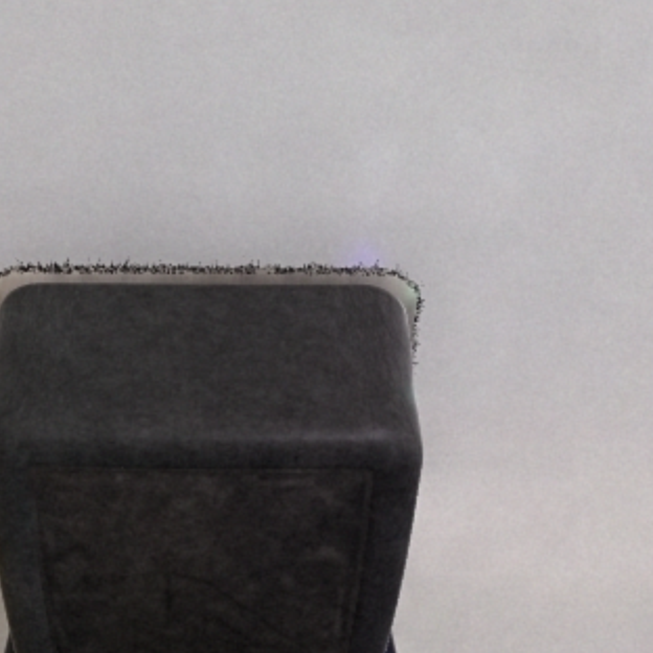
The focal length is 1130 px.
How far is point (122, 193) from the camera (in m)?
0.178
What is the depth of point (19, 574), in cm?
13.1
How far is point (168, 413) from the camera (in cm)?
11.9
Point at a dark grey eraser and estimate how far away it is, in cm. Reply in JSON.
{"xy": [256, 469], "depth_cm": 12.0}
